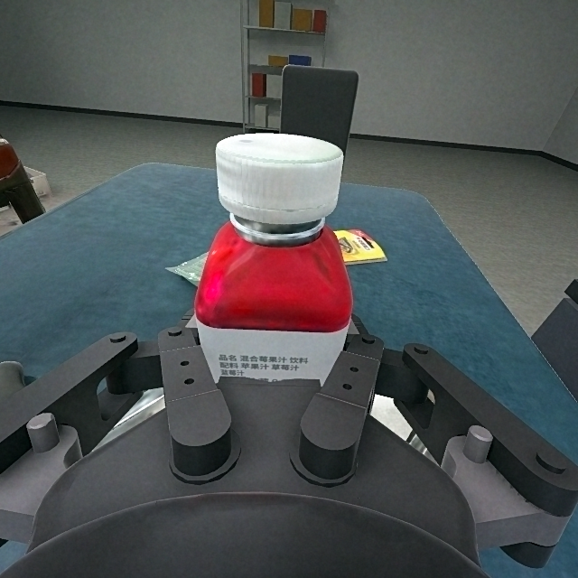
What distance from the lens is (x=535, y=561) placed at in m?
0.065

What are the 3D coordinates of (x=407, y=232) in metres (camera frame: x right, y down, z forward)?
(0.217, -0.103, 0.533)

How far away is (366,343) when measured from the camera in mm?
111

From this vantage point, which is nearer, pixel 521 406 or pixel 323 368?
pixel 323 368

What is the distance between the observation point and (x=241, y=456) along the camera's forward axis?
0.062m

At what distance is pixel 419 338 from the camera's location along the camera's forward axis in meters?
0.321

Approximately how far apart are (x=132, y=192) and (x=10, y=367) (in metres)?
0.472

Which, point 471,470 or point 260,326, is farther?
point 260,326

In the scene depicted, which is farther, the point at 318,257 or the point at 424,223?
the point at 424,223

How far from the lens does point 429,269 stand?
0.436 meters

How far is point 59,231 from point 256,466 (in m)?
0.536

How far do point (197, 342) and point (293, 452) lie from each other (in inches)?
2.74

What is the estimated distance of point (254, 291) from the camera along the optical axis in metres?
0.095

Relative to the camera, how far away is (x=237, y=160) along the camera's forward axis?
0.080 m

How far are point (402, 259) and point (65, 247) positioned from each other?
1.632 ft

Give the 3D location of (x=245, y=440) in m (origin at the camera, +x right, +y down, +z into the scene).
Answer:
(-0.010, 0.034, 0.066)

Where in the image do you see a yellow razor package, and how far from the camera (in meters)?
(349, 247), 0.444 meters

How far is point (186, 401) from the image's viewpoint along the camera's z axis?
65 mm
